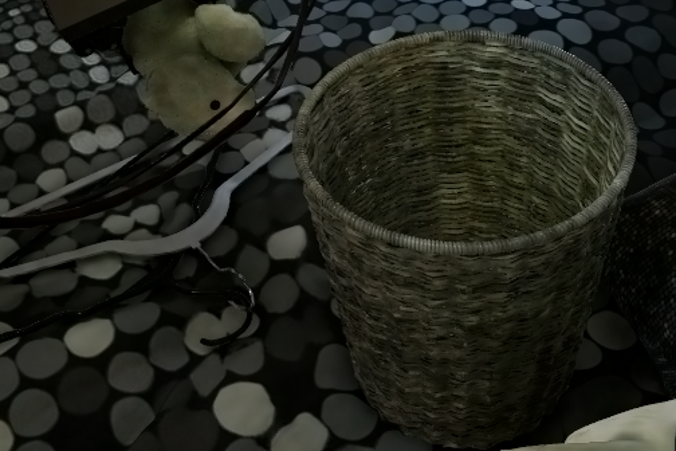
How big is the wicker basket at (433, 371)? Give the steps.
Actual span ≈ 35.2 cm
Edge pixels: (383, 422), (496, 32)
Span in pixels = √((496 − 383)² + (422 − 32)²) = 406 px
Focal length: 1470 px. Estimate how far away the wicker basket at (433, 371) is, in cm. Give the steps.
Depth = focal length × actual span ÷ span in pixels = 1470 × 35.2 ÷ 406 = 127.4 cm
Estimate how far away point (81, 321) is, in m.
1.305
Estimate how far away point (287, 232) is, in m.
1.415
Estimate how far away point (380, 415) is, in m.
1.297
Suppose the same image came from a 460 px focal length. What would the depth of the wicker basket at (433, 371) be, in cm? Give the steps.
Depth = focal length × actual span ÷ span in pixels = 460 × 35.2 ÷ 406 = 39.9 cm
